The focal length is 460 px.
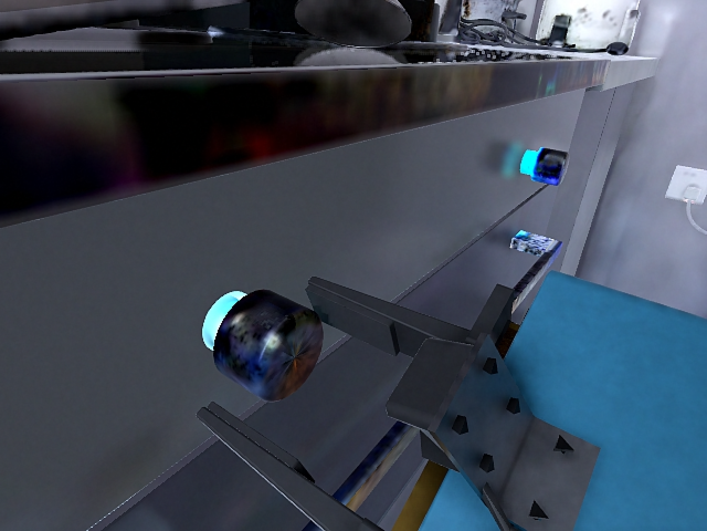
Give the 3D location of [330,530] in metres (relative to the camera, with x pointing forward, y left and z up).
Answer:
(0.129, 0.006, -0.073)

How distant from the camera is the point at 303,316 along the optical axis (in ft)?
0.584

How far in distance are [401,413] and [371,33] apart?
1.172ft

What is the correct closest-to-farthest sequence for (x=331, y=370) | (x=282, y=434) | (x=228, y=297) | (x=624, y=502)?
(x=624, y=502) < (x=228, y=297) < (x=282, y=434) < (x=331, y=370)

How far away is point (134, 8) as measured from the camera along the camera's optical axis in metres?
0.159

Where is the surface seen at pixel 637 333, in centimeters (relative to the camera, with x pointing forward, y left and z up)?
(13.7, -8.4, -2.0)

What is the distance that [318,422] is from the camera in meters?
0.304

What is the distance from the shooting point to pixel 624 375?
13.0 cm

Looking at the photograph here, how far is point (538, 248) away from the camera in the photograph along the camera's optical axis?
1.861 feet

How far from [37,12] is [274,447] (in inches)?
5.67

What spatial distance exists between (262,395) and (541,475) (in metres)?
0.100

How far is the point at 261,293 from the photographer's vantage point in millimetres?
186

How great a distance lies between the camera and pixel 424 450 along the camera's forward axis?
12.1 centimetres

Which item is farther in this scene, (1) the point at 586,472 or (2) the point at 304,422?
(2) the point at 304,422

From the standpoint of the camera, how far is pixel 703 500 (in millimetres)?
108

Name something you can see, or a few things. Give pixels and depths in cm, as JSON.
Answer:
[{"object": "black stove knob", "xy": [242, 337], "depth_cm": 17.1}]

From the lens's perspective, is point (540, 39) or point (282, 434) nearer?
point (282, 434)
